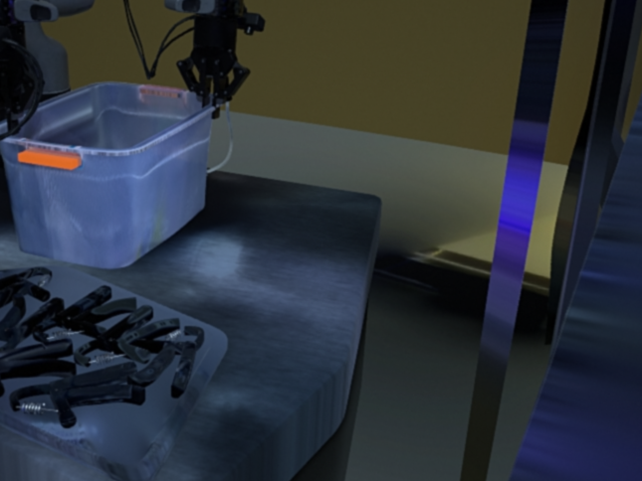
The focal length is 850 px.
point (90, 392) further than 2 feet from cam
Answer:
yes
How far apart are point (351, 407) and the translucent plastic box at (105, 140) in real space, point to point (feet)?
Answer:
2.3 feet
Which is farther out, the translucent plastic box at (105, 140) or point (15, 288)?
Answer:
the translucent plastic box at (105, 140)
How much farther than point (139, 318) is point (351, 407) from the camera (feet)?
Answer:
1.4 feet
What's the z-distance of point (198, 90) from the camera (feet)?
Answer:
5.0 feet
